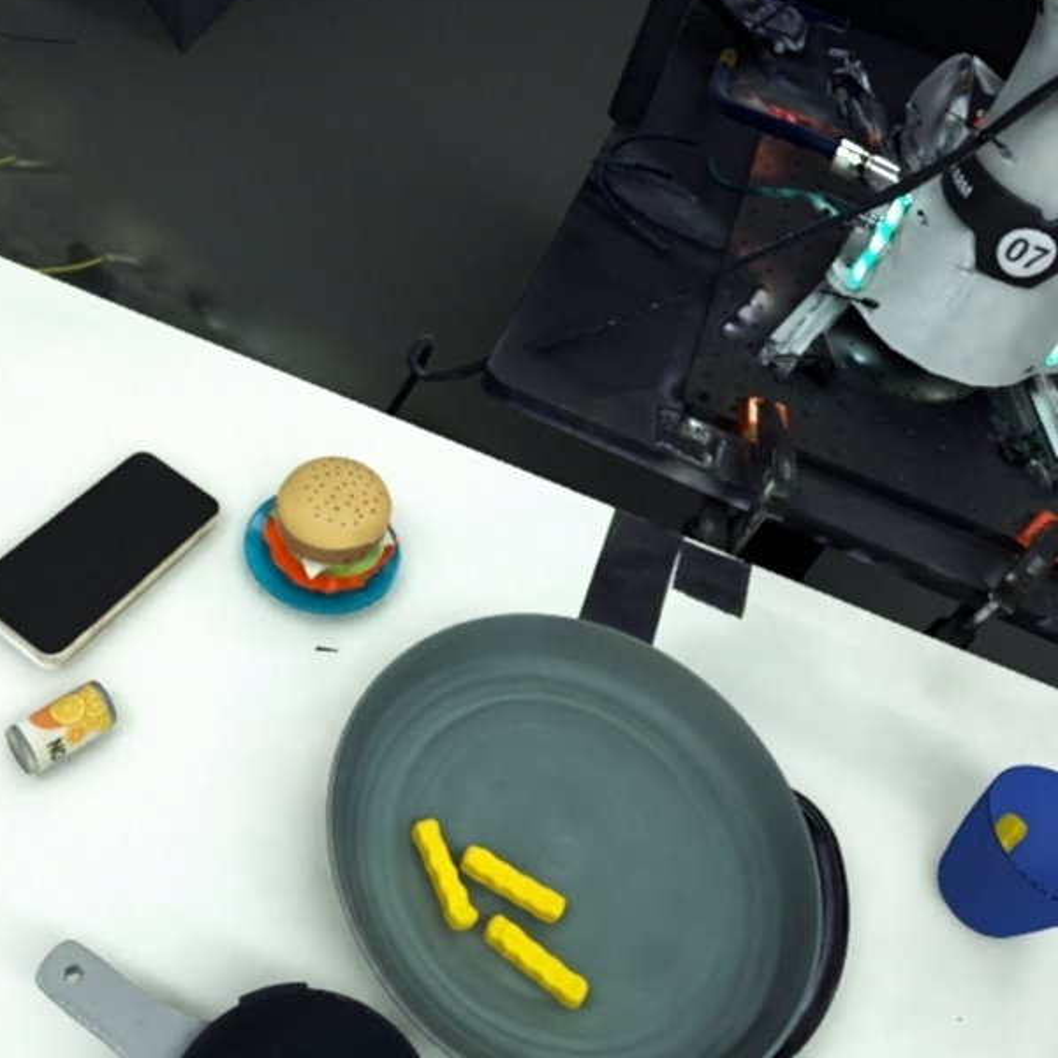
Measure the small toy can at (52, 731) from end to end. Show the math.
Real size ≈ 5.6 cm
Endpoints: (14, 755), (110, 697)
Size in pixels = √((110 - 14)² + (755 - 697)²) = 112 px
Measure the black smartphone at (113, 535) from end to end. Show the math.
Real size ≈ 14.9 cm
Endpoints: (3, 635), (181, 475)
Size in pixels = √((181 - 3)² + (635 - 475)²) = 239 px
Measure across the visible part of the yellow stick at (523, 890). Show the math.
Real size ≈ 5.3 cm
Endpoints: (465, 855), (561, 914)
Size in pixels = √((561 - 465)² + (914 - 855)²) = 113 px
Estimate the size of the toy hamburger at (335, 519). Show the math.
Real size ≈ 8.2 cm
Endpoints: (283, 571), (380, 475)
Size in pixels = √((380 - 283)² + (571 - 475)²) = 136 px
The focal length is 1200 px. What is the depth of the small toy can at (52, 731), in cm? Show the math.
Depth = focal length × real size / size in pixels = 1200 × 5.6 / 112 = 60.0 cm
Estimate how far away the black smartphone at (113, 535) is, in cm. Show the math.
Depth = focal length × real size / size in pixels = 1200 × 14.9 / 239 = 74.8 cm
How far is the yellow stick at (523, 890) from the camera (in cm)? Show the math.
Depth = focal length × real size / size in pixels = 1200 × 5.3 / 113 = 56.3 cm
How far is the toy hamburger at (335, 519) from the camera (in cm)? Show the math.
Depth = focal length × real size / size in pixels = 1200 × 8.2 / 136 = 72.4 cm
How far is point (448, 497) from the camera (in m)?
0.812
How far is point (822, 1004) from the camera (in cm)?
59.2
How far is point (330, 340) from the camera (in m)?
1.971
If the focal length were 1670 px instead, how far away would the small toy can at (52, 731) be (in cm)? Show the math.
Depth = focal length × real size / size in pixels = 1670 × 5.6 / 112 = 83.5 cm
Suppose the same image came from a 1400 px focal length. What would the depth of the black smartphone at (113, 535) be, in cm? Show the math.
Depth = focal length × real size / size in pixels = 1400 × 14.9 / 239 = 87.3 cm
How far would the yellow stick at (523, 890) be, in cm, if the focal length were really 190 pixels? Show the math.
Depth = focal length × real size / size in pixels = 190 × 5.3 / 113 = 8.9 cm
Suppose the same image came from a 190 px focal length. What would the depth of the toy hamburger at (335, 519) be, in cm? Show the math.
Depth = focal length × real size / size in pixels = 190 × 8.2 / 136 = 11.5 cm
